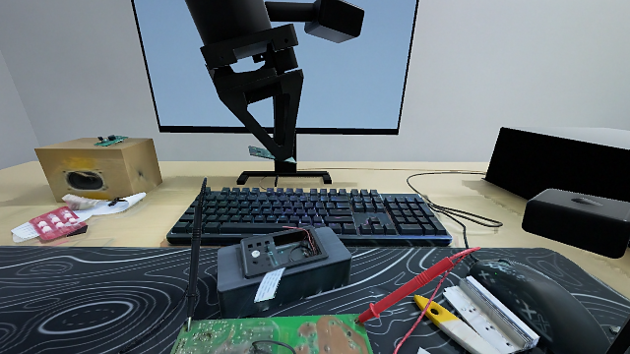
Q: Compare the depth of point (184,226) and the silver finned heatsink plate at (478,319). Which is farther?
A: Point (184,226) sits farther back.
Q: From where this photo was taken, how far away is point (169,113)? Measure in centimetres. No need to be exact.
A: I'd estimate 49 cm.
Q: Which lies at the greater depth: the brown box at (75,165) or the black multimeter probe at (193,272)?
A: It would be the brown box.
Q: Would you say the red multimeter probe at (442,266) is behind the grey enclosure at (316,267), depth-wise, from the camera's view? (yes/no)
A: no
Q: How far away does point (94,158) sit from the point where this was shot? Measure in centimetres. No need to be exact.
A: It's 44 cm away.
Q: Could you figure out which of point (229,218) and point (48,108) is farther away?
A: Point (48,108) is deeper.
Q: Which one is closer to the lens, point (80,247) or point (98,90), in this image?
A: That would be point (80,247).
